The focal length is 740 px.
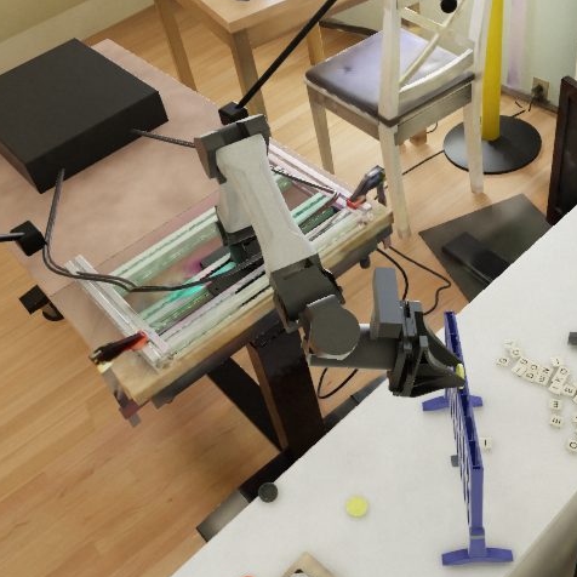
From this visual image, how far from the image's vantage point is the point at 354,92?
2.21 meters

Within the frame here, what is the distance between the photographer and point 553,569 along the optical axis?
1307 mm

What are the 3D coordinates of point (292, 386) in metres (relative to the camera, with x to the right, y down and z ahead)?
(0.009, 0.206, 1.576)

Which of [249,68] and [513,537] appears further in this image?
[249,68]

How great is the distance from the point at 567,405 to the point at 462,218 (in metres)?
1.31

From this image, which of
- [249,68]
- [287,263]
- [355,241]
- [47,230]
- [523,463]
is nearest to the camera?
[287,263]

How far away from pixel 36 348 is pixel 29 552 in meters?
0.70

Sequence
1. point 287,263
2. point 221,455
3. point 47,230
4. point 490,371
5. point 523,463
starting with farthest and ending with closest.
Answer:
point 221,455, point 47,230, point 490,371, point 523,463, point 287,263

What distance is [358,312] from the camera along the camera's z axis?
7.410 feet

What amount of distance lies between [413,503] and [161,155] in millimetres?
994

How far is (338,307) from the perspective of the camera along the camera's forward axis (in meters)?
0.85

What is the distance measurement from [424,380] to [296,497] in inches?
14.54

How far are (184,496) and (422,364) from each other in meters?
1.20

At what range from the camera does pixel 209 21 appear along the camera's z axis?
7.522 feet

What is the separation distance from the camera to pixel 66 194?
5.541ft

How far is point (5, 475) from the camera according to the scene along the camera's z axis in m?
2.08

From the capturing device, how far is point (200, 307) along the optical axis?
1.37 m

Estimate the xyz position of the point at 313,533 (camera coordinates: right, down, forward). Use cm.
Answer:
(3.8, 37.5, 114.3)

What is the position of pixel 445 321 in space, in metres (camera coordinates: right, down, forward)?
(0.226, 0.048, 1.064)

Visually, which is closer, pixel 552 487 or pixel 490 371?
pixel 552 487

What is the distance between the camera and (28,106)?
181.5 centimetres

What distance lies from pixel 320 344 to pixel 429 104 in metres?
1.49

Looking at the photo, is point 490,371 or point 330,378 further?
point 330,378
